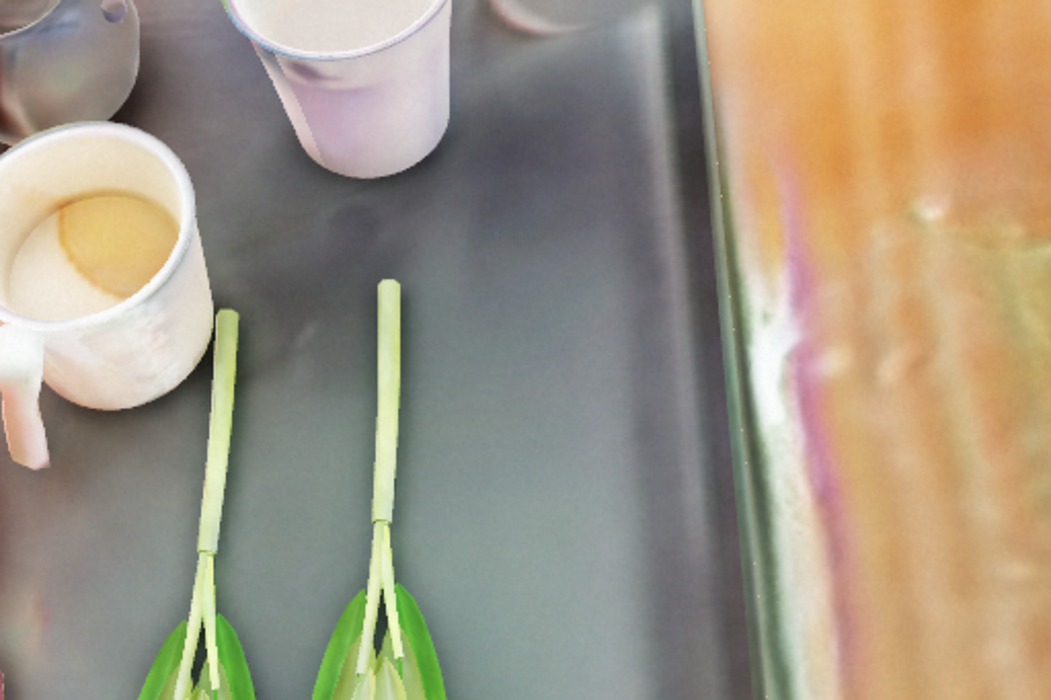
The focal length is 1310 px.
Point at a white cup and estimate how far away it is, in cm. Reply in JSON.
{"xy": [376, 17], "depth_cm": 49.6}
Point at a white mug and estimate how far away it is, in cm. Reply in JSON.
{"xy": [83, 247], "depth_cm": 45.0}
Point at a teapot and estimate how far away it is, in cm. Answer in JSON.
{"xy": [76, 64], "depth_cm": 47.3}
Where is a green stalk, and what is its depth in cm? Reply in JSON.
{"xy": [384, 454], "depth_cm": 43.8}
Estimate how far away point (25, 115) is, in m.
0.48
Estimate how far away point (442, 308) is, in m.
0.47
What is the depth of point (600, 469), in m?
0.44
